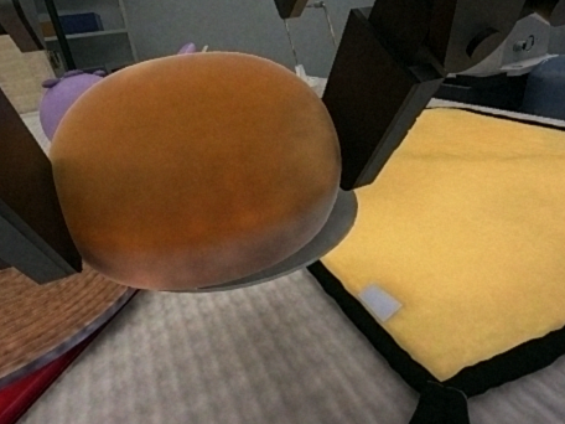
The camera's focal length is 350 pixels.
Query: Out of the yellow towel at [441, 282] and the spot at pixel [483, 391], which one is the farther away?
Result: The yellow towel at [441, 282].
Query: Are the camera and the spot at pixel [420, 234] separated by more than 3.7 in?
Result: Yes.
Query: So how far away from us is the spot at pixel [403, 169] in this picture?
Result: 10.6 in.
Query: Which is farther away in this picture, the spot at pixel [252, 388] or the spot at pixel [368, 154]?
Result: The spot at pixel [252, 388].
Query: Say the depth of the spot at pixel [564, 258].
Result: 6.5 in.
